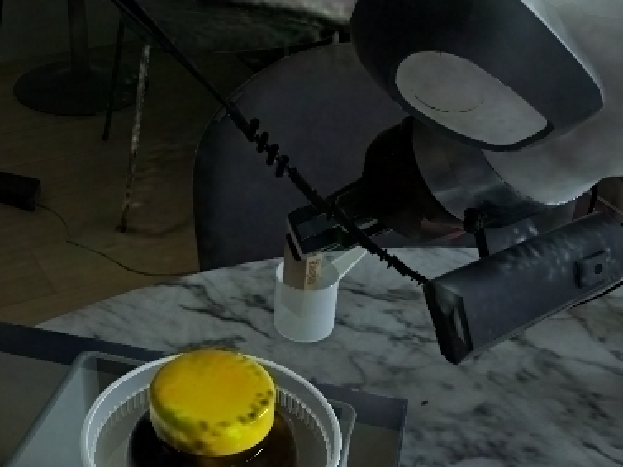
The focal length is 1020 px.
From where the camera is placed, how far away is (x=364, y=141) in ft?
3.70

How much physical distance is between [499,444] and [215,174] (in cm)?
54.3

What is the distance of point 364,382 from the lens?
0.71 m

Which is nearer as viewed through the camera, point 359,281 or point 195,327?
point 195,327

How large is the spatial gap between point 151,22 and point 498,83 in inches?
5.59

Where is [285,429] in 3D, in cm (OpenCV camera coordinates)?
(-1.2, 9.0, 46.3)

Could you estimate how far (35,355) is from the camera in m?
0.56

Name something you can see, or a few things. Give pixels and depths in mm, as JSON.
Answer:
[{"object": "small plastic cup", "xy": [319, 316], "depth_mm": 731}]

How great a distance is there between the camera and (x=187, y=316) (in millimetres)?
763

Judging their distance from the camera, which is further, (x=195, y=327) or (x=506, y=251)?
(x=195, y=327)

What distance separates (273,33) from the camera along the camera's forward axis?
2.11m

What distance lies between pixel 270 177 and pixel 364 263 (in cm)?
31.6

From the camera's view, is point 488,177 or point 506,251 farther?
point 506,251

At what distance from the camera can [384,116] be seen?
1.12 m

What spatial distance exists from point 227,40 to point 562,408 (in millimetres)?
1512

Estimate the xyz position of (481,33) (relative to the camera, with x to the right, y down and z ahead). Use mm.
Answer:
(66, -78, 409)

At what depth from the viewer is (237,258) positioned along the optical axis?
115.5cm

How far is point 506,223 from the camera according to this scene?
553mm
